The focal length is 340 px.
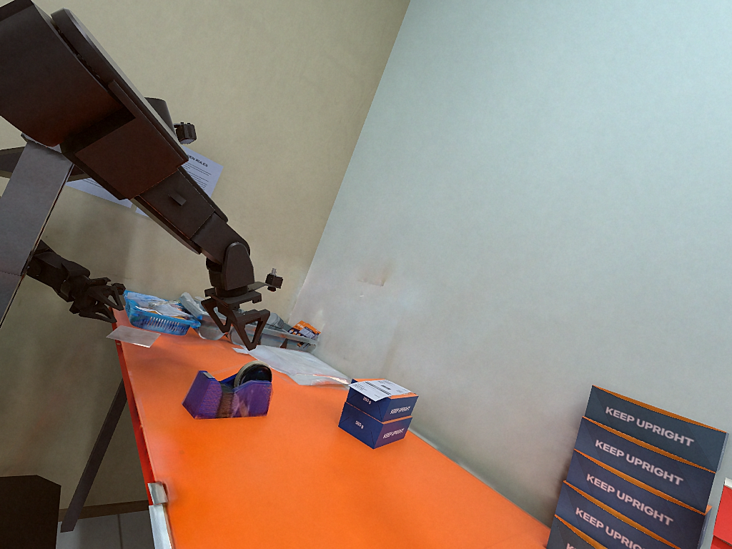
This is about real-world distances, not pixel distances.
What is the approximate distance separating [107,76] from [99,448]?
136.7 cm

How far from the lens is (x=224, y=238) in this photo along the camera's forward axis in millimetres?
570

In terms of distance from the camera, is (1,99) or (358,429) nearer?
(1,99)

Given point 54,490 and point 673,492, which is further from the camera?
point 54,490

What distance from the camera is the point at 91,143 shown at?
367 millimetres

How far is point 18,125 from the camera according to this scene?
1.045 feet

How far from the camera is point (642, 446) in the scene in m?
0.547

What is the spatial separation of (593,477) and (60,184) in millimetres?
1172

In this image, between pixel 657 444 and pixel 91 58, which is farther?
pixel 657 444

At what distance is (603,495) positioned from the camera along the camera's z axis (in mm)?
564

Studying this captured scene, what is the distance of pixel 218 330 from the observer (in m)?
1.185

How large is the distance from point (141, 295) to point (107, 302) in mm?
303

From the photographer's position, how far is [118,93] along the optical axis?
351 millimetres

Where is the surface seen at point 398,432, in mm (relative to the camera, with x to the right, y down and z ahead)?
(82, 397, 848)

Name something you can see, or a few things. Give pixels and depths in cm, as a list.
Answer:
- navy food box (600, 437): 58.6 cm
- clear plastic bag (121, 334): 90.2 cm
- tape dispenser (200, 392): 62.4 cm

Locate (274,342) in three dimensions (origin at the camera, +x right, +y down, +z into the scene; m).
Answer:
(-0.362, 0.271, 1.338)

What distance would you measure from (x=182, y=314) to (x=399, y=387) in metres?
0.743

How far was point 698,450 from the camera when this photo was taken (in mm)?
502
